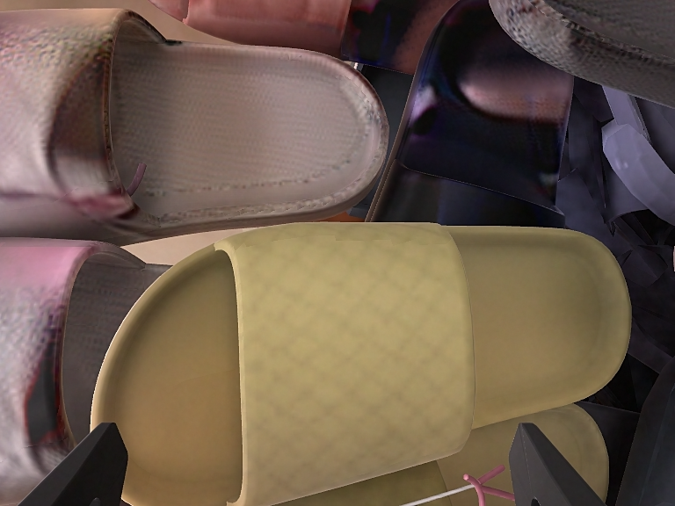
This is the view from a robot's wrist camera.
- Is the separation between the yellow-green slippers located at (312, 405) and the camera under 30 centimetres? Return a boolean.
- True
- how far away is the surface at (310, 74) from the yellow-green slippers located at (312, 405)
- 18.0 centimetres.
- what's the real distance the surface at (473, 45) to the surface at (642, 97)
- 12.8 centimetres.
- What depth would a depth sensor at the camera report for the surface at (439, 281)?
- 18.4 centimetres.
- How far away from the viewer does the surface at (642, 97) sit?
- 20.3 centimetres.
